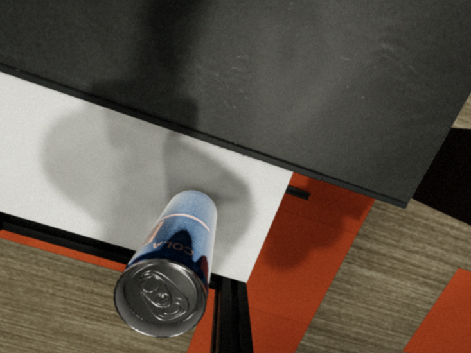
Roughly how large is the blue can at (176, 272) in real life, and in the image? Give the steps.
True size ≈ 11.5 cm
Edge pixels: (137, 331), (217, 213)
Apparent size = sqrt((217 - 137)^2 + (331 - 213)^2) = 143 px
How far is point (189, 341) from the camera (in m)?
1.190
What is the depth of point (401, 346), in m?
1.209
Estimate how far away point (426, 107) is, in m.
0.234
